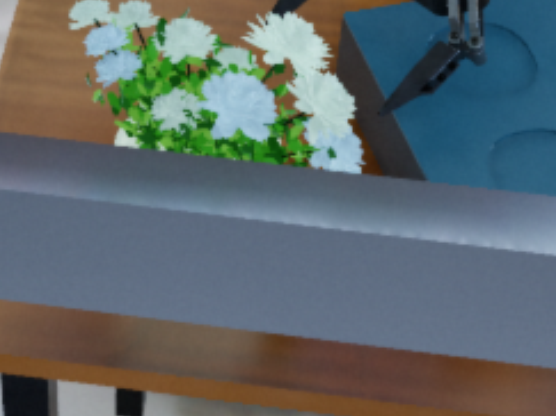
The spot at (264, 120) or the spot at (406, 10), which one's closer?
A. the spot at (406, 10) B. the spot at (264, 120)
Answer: B.
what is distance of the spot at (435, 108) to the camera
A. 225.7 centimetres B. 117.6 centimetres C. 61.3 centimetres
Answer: B.
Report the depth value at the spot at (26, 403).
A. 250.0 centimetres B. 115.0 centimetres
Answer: B.
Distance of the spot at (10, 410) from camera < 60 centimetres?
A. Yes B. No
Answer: B.
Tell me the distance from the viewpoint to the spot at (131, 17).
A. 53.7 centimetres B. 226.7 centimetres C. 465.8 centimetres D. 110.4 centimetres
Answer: D.
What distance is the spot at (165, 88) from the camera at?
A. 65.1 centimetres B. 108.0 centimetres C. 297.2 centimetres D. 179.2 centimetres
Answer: B.
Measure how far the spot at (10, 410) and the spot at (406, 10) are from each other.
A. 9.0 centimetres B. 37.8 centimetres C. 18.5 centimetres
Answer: B.
